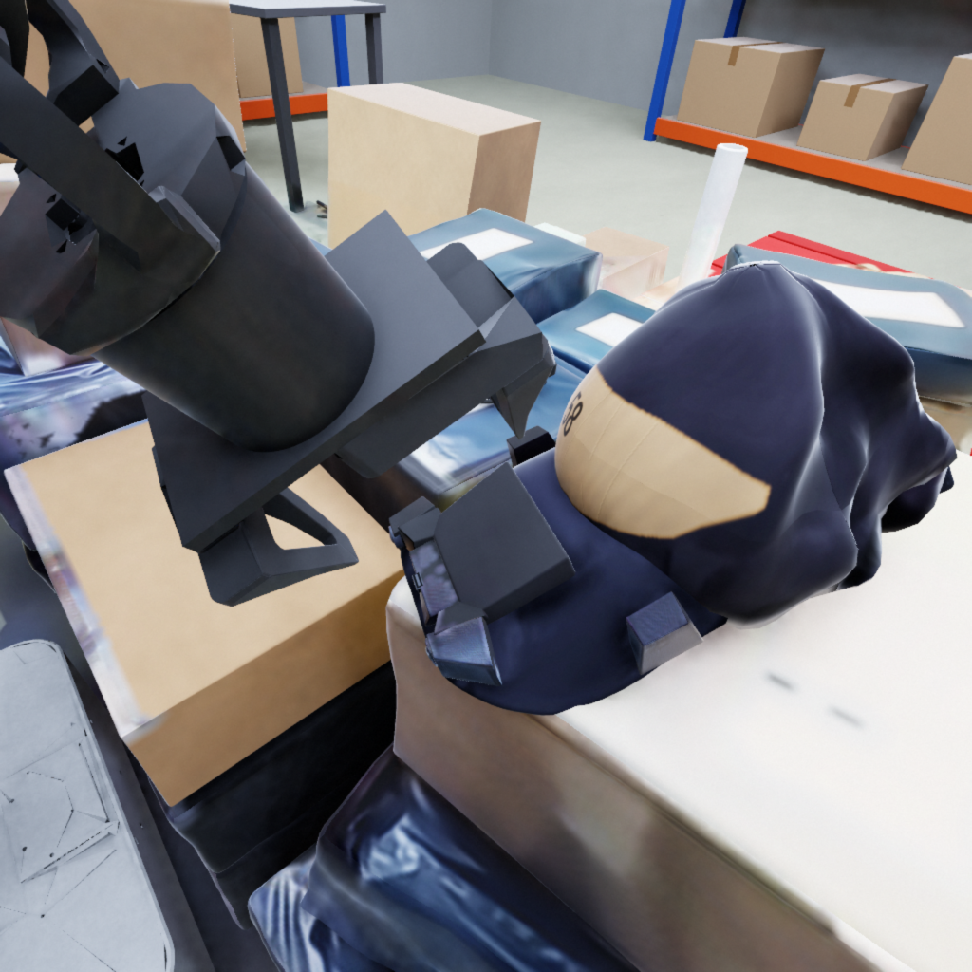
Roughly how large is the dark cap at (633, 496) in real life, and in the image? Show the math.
Real size ~ 27.6 cm
Endpoints: (412, 595), (914, 372)
Size in the image = sqrt((914 - 412)**2 + (595 - 372)**2) = 549 px
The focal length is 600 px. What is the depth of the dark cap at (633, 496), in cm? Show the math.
Depth = focal length * real size / size in the image = 600 * 27.6 / 549 = 30.2 cm
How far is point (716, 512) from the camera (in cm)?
26.2
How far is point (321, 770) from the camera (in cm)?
56.2
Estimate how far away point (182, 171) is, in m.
0.11
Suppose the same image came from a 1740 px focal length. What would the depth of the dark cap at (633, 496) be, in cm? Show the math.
Depth = focal length * real size / size in the image = 1740 * 27.6 / 549 = 87.5 cm
